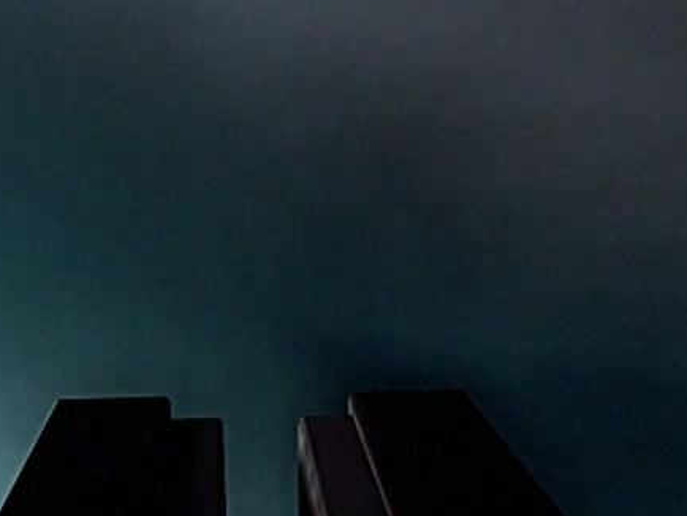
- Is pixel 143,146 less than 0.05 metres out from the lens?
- No
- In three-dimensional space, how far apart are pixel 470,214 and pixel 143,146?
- 0.023 metres
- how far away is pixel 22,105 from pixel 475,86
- 0.032 metres
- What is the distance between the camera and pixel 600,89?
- 0.069 metres
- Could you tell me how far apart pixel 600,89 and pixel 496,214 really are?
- 0.010 metres
